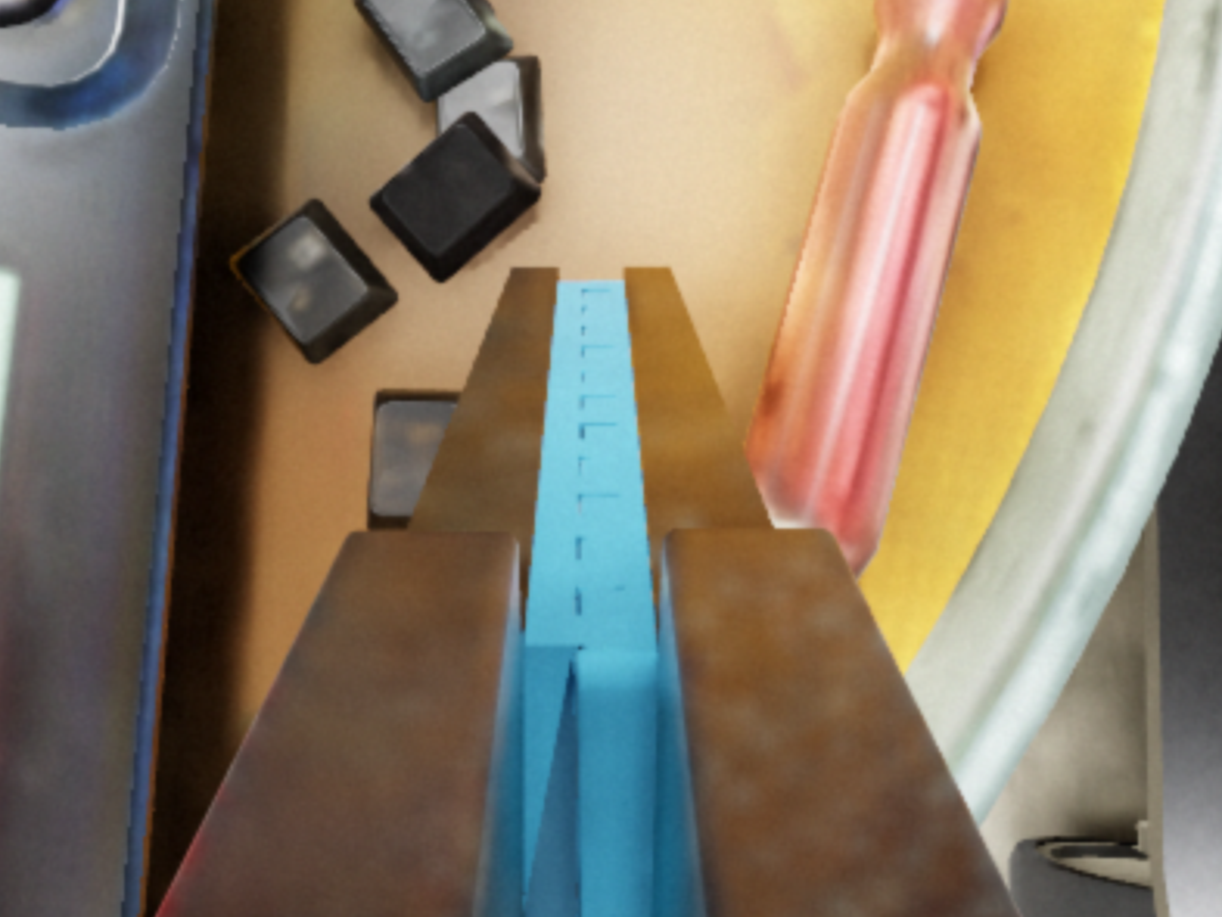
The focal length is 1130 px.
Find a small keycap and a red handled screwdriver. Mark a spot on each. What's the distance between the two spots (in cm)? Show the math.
Small keycap: pixel (328, 271), depth ≈ 10.6 cm
Red handled screwdriver: pixel (847, 256), depth ≈ 9.7 cm
Difference across the image ≈ 4.7 cm
Depth difference = 10.6 − 9.7 = 0.9 cm
Total distance = √(difference across the image² + depth difference²) = √(4.7² + 0.9²) = 4.8 cm
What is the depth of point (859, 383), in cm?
9.4
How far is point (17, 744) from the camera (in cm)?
7.3
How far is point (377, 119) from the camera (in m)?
0.112
